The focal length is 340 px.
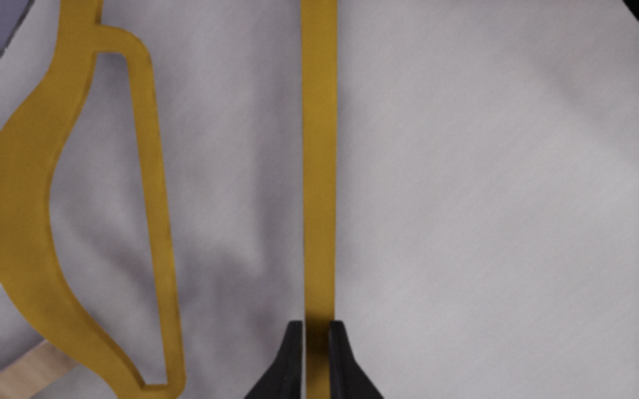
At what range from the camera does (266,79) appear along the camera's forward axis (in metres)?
0.15

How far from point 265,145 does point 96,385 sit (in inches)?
7.12

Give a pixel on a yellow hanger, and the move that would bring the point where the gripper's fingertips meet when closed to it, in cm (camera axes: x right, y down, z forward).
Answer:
[24, 195], offset (-11.1, -6.4, -2.2)

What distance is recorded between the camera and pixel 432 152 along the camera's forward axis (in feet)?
0.52

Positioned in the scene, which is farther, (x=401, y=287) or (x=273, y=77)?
(x=401, y=287)

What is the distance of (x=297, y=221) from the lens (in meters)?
0.17

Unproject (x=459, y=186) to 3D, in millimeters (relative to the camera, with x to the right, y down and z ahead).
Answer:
(67, -6, 163)

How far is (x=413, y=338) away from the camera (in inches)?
7.37

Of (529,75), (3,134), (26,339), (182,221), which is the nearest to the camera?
(3,134)

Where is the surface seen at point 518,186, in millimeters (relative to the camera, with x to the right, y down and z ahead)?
(94, -6, 161)

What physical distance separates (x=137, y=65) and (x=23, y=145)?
5.2cm

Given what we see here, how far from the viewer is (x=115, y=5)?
5.80 inches

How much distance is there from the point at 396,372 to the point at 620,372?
12.2 centimetres

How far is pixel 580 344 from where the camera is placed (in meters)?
0.18

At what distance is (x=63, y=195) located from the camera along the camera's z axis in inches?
6.80

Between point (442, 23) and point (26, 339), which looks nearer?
point (442, 23)

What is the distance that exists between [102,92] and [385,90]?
12.9 centimetres

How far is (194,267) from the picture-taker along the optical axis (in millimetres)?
181
